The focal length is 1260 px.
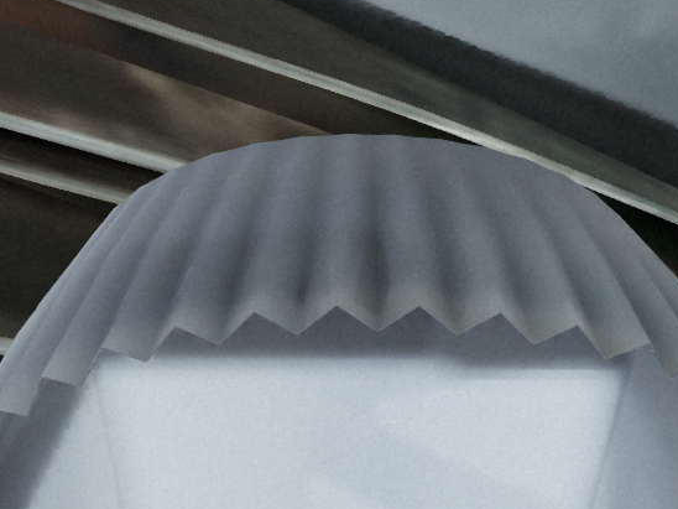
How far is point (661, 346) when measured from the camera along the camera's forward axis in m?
0.076

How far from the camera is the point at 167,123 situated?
355mm

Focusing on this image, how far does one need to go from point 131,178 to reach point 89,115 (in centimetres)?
2.1

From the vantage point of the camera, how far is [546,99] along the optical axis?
47.3 cm

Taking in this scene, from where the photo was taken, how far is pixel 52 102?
0.338 m

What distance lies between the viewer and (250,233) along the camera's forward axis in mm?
81

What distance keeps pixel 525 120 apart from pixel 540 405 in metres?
0.343

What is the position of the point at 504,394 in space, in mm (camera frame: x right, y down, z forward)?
(16, 13, 118)

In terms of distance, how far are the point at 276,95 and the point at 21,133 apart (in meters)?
0.138

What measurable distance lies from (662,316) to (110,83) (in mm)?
298

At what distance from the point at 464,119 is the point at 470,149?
32.6cm

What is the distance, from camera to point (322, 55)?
1.335ft

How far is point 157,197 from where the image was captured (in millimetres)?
92

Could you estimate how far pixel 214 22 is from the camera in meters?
0.391

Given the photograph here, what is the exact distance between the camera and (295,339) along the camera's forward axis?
11.3 cm

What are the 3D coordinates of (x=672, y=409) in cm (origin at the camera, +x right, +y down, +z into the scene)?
(2.8, 1.3, 10.7)

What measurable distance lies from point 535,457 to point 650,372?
2.1 centimetres

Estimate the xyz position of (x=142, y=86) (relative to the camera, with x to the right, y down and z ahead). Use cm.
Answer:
(-5.7, -4.9, 36.7)
